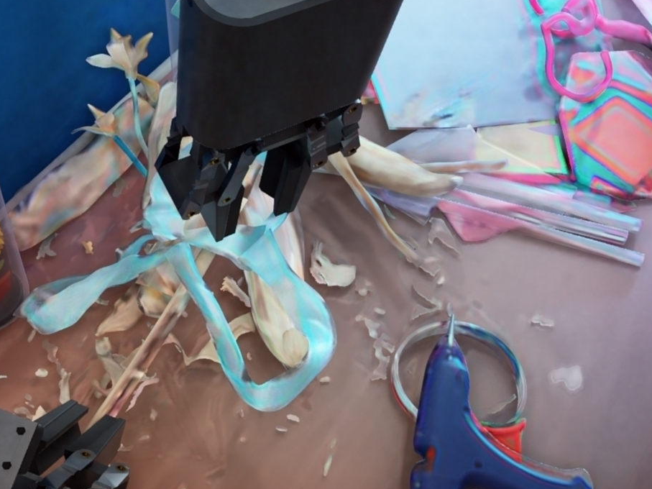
does the light blue ribbon seen at [75, 298] exceed 50 centimetres in distance from the camera
Return a boolean.
true
The coral packet seen at [610, 144] or the spot at [251, 45]: which one is nearer the camera?
From the camera's viewpoint, the closer of the coral packet seen at [610, 144] and the spot at [251, 45] is the spot at [251, 45].
How far is it from the blue glue gun seen at [474, 464] over to the coral packet seen at [610, 144]?
A straight line from the blue glue gun seen at [474, 464] to the coral packet seen at [610, 144] would be 32.1 centimetres long.
I'm checking: the pale cream note seen at [536, 146] further than 57 centimetres from the camera? Return a boolean.
true
Tell me the distance between the camera and the spot at [530, 33].
The scene depth at the spot at [530, 33] is 90.6 centimetres.
Of the spot at [539, 21] and the blue glue gun seen at [474, 464], which sits deeper in the scene?
Depth comparison of the spot at [539, 21] and the blue glue gun seen at [474, 464]: the farther is the spot at [539, 21].
Let me know the depth of the spot at [213, 117].
In this image, the depth of the spot at [213, 117] is roughly 43.2 centimetres.
Work out whether the spot at [62, 204] or the spot at [415, 47] is the more distant one.
As for the spot at [62, 204] and the spot at [415, 47], the farther away is the spot at [415, 47].
